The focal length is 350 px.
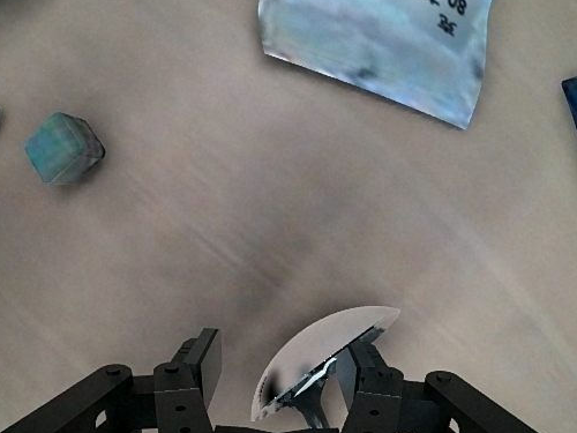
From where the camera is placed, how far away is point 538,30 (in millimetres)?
152

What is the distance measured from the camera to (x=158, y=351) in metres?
0.161

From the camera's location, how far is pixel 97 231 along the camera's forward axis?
0.155 metres

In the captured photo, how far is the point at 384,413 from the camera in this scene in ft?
0.238

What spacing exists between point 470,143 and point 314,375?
137 millimetres

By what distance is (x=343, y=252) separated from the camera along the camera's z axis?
160 mm

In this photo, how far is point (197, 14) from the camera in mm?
148

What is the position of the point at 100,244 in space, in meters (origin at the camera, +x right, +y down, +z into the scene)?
(-0.091, 0.013, 0.156)

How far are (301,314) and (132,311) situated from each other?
8.4 centimetres

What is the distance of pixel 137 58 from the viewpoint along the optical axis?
149mm

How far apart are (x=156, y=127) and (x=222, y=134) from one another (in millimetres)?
31

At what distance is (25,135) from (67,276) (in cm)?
7.9

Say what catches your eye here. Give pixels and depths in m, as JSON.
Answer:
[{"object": "small block", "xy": [62, 137], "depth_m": 0.126}]

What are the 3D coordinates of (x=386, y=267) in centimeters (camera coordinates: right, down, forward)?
(4.6, 2.4, 16.1)

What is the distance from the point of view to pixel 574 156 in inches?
6.28
